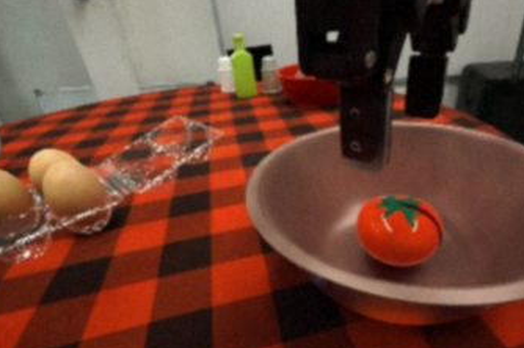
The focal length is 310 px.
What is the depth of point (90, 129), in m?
0.55
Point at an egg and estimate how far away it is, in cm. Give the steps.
Position in the image: (63, 195)
Edge pixels: (61, 161), (84, 212)
Apparent size = sqrt((84 - 61)^2 + (212 - 161)^2) = 56 px
Actual size ≈ 4.6 cm
Distance from the camera = focal length * actual size / apparent size = 310 * 4.6 / 56 = 25.5 cm
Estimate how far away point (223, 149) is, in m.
0.44
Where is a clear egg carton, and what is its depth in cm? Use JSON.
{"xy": [10, 234], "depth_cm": 27.1}
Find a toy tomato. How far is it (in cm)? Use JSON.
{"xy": [405, 201], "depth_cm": 22.2}
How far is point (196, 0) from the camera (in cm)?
132.0
